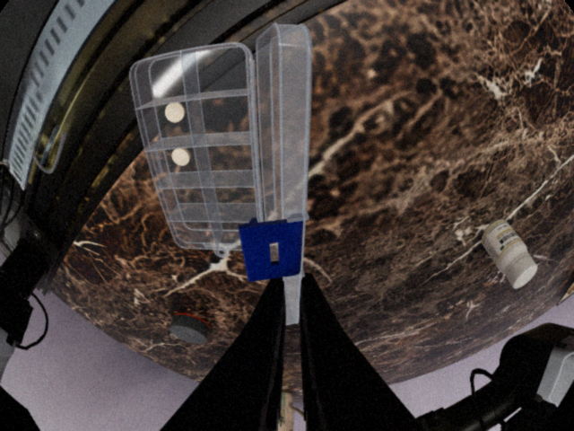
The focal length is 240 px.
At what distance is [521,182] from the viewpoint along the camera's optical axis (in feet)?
0.46

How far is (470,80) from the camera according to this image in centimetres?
10.3

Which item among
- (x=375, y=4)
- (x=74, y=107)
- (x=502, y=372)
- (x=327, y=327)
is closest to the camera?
(x=327, y=327)

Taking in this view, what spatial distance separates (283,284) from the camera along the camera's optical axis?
0.09 m

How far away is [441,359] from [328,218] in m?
0.49

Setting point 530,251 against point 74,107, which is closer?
point 74,107

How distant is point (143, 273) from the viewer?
220 mm

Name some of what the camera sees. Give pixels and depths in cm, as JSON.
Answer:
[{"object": "small white pill bottle", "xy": [510, 251], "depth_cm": 13.6}, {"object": "clear pill organizer box", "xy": [202, 208], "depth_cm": 15.7}]

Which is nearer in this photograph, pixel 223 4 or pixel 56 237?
pixel 223 4

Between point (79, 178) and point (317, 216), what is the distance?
0.20 metres

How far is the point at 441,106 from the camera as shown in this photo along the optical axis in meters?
0.12

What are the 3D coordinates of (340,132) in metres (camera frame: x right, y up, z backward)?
(0.031, 0.048, -0.132)

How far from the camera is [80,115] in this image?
120mm

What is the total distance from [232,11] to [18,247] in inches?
15.20

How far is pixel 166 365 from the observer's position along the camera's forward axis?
43.1cm

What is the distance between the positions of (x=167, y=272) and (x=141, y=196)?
0.292ft

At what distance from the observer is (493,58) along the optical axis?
0.09 metres

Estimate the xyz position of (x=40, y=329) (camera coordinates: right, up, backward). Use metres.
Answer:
(-0.527, -0.245, -0.280)
